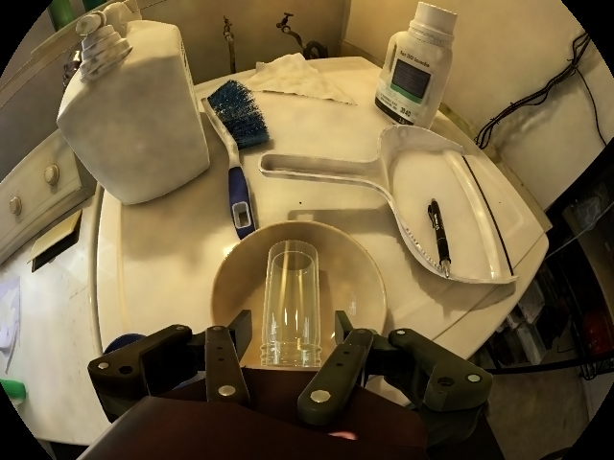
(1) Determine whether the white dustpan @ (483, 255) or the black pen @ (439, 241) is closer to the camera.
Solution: The black pen.
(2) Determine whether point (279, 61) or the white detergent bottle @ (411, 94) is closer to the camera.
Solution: The white detergent bottle @ (411, 94).
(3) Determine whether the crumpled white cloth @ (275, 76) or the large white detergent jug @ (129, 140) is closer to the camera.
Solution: The large white detergent jug.
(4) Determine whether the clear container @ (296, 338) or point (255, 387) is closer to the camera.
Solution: Point (255, 387).
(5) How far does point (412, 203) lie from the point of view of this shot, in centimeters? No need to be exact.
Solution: 28 centimeters.
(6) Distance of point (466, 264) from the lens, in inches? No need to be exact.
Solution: 9 inches.
